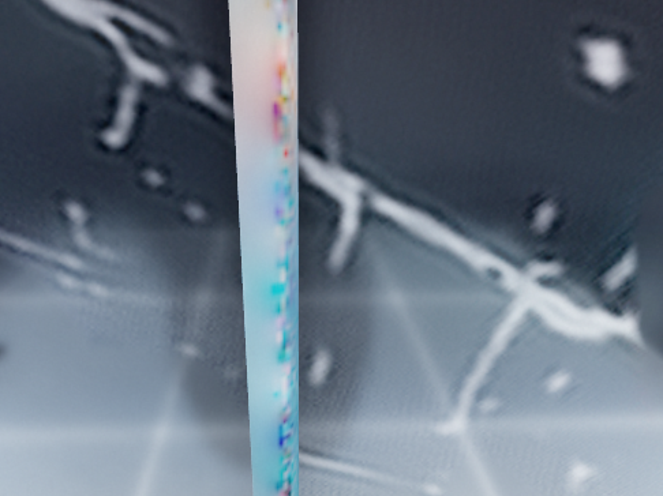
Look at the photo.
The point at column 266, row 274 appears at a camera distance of 5.9 centimeters.
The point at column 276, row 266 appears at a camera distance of 5.9 centimeters.
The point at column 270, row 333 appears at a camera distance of 6.2 centimeters.
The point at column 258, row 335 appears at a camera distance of 6.2 centimeters.
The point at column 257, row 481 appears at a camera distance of 7.1 centimeters.
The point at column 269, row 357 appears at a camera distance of 6.3 centimeters.
